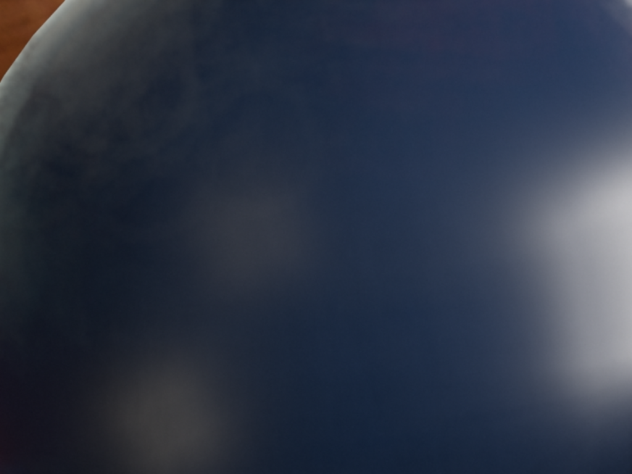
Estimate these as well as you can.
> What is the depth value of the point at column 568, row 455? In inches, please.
1.2 inches
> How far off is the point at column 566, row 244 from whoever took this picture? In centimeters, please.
3.0 centimeters
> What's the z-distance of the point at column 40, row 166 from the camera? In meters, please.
0.034 meters
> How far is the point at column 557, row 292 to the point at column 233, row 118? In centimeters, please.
2.1 centimeters
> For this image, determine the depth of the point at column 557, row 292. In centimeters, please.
2.9 centimeters
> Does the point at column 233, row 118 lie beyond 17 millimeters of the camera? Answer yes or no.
yes
